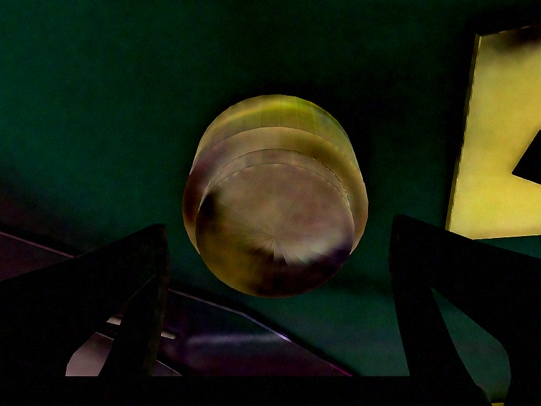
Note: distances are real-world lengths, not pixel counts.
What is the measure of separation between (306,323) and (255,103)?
0.09 meters

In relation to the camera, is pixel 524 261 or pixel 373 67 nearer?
pixel 524 261

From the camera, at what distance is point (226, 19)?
143 mm

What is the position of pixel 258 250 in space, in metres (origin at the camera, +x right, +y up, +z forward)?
(-0.003, -0.012, 0.135)

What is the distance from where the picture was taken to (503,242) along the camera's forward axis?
178mm

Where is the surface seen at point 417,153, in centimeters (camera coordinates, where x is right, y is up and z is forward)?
(4.5, 1.5, 16.2)

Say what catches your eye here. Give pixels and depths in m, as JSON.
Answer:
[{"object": "small black rectangle", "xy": [534, 168], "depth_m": 0.157}]

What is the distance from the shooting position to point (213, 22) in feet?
0.47

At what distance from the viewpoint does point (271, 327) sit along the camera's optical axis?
0.20 metres

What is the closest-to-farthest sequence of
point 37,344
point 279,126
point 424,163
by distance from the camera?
1. point 37,344
2. point 279,126
3. point 424,163

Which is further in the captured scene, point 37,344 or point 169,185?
point 169,185

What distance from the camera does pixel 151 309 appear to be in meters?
0.12

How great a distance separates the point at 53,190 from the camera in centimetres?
16.9

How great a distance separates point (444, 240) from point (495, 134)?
7.3cm

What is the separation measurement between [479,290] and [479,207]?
94 millimetres

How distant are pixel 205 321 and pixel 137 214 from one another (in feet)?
0.16

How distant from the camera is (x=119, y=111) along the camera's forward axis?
156 millimetres

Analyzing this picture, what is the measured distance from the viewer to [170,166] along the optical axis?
16.5 centimetres
